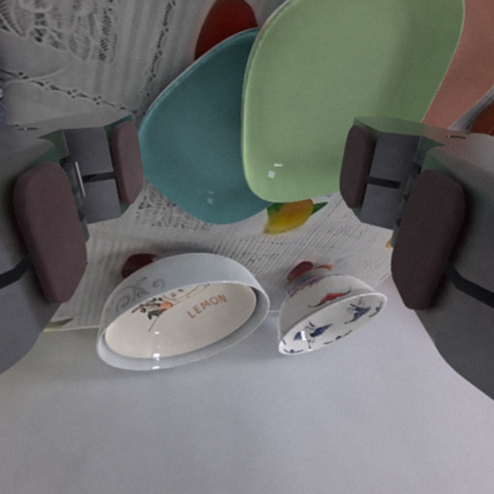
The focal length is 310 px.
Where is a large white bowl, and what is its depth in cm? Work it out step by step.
Position in the image: (193, 270)
Endpoints: (97, 334), (260, 285)
Size in the image = √((260 - 97)² + (334 - 285)²) = 170 px
True size ≈ 16.8 cm
Distance from the camera = focal length × true size / size in the image = 310 × 16.8 / 170 = 30.6 cm
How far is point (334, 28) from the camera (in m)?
0.188
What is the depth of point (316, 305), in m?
0.419
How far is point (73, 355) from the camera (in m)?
0.412
